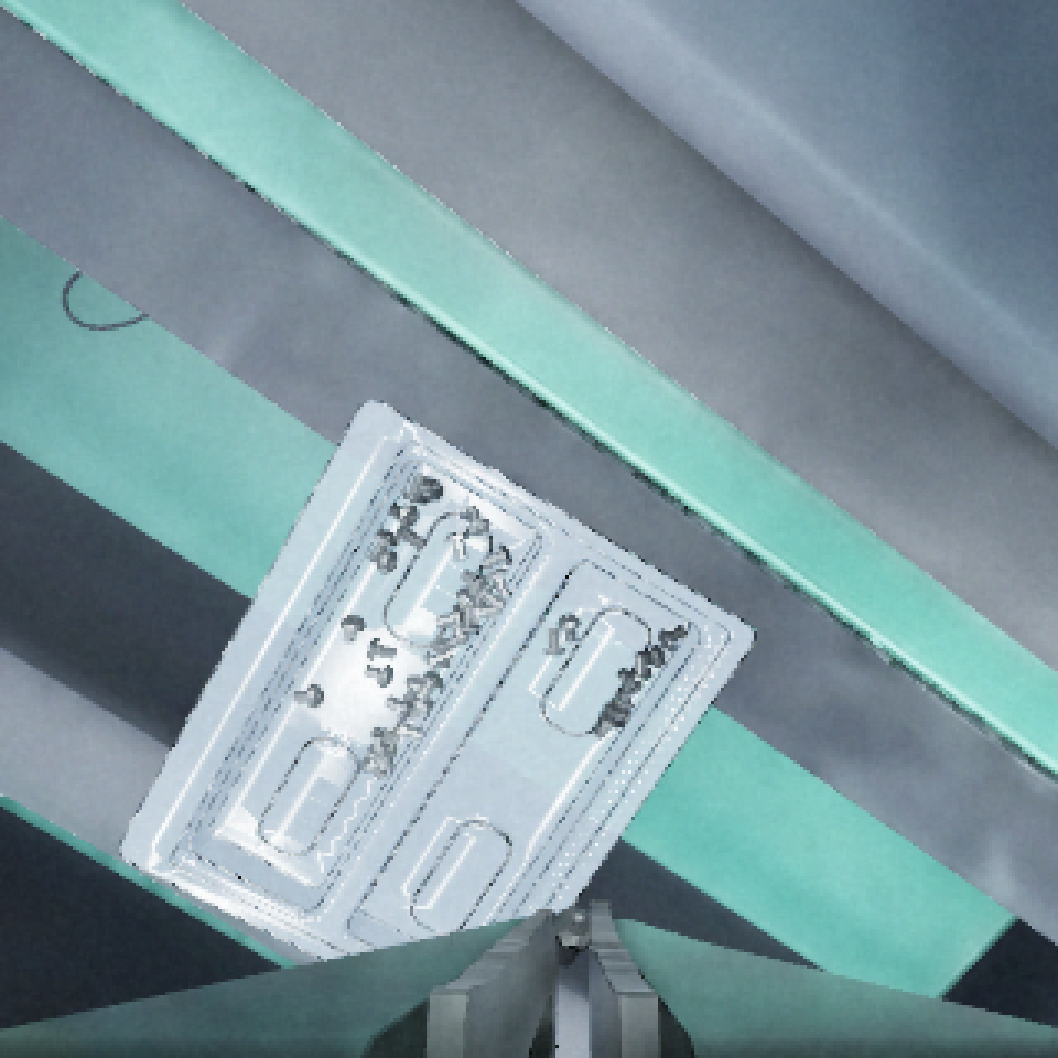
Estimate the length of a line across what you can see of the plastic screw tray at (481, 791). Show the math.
Actual size ≈ 11.3 cm
Edge pixels: (241, 623), (612, 846)
Size in the image = √((612 − 241)² + (846 − 623)²) = 433 px
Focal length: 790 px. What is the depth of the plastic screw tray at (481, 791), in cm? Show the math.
Depth = focal length × actual size ÷ size in the image = 790 × 11.3 ÷ 433 = 20.6 cm
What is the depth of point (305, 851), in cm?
22.4
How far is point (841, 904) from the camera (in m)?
0.352
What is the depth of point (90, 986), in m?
0.297
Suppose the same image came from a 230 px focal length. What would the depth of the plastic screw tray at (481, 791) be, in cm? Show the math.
Depth = focal length × actual size ÷ size in the image = 230 × 11.3 ÷ 433 = 6.0 cm
